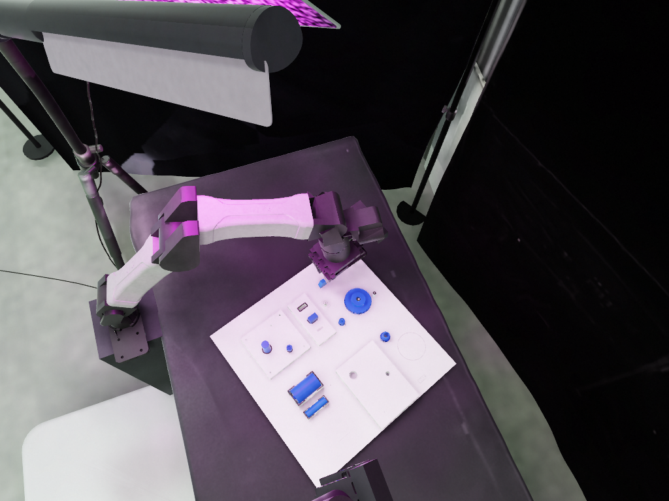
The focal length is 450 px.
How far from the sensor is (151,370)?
1161 millimetres

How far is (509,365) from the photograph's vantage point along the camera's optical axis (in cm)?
174.0

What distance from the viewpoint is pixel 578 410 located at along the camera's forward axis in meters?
1.446

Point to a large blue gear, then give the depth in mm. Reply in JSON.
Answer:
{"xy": [355, 307], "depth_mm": 1022}

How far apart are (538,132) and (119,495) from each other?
1515 mm

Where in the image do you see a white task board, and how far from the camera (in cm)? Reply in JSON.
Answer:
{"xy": [385, 380], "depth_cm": 94.9}

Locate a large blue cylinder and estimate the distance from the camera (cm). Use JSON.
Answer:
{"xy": [302, 387], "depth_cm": 91.8}

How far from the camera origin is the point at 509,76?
112.0cm

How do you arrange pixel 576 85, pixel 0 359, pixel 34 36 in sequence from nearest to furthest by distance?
pixel 34 36 → pixel 576 85 → pixel 0 359

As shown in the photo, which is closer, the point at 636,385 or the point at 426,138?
the point at 636,385

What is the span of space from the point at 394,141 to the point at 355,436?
3.992 feet

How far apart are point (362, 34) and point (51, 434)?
5.046 feet

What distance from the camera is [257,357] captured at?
3.167 feet

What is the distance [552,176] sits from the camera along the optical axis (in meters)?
1.122

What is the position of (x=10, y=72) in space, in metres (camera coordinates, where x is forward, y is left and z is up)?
(1.551, 1.111, 0.611)

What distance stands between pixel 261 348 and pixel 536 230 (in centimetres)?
81.9

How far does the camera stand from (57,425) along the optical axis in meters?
1.386

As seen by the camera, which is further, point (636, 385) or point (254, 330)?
point (636, 385)

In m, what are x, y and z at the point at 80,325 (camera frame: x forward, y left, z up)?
(1.750, 0.985, -0.292)

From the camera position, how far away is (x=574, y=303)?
126.5 centimetres
